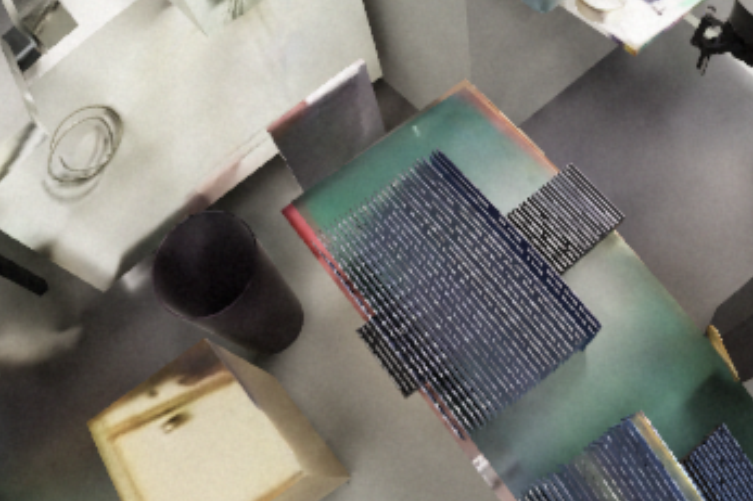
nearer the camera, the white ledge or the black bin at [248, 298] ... The white ledge
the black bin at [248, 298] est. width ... 0.219 m
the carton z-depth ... 0.991 m
